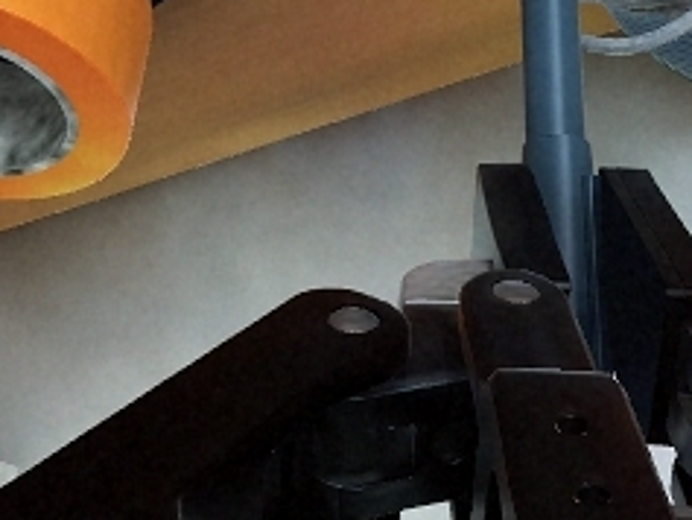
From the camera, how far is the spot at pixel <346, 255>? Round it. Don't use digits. nineteen inches
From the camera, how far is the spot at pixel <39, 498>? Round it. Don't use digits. four inches
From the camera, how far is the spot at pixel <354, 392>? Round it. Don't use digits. five inches
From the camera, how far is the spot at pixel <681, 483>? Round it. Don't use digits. five inches
